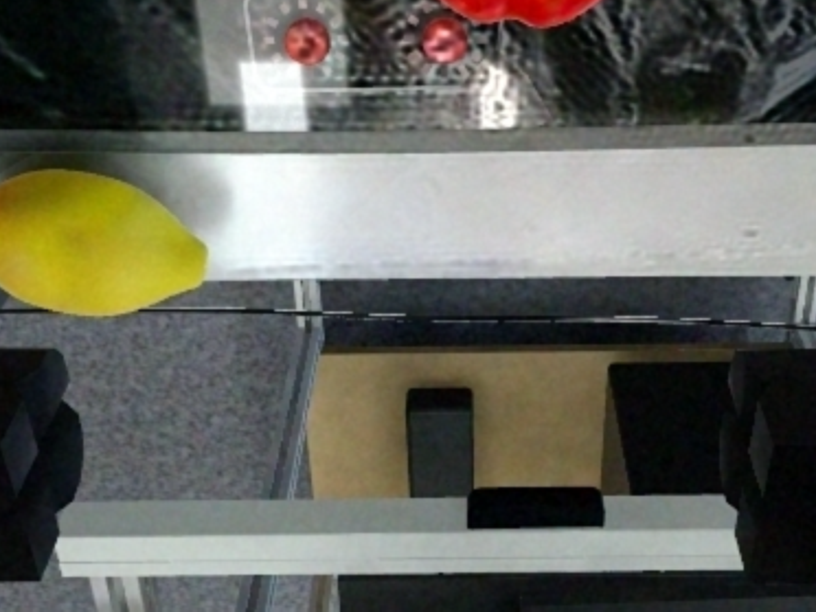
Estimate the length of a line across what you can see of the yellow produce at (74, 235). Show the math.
Real size: about 3.8 cm
Opposite edges: (62, 311), (85, 173)
Apparent size = sqrt((85 - 62)^2 + (311 - 173)^2) = 140 px
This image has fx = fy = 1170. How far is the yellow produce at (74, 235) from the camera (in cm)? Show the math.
Depth = focal length * real size / apparent size = 1170 * 3.8 / 140 = 31.8 cm
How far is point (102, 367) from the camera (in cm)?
114.8
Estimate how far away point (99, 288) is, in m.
0.309
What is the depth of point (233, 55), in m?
0.311
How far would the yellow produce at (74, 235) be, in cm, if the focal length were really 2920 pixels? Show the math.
Depth = focal length * real size / apparent size = 2920 * 3.8 / 140 = 79.3 cm
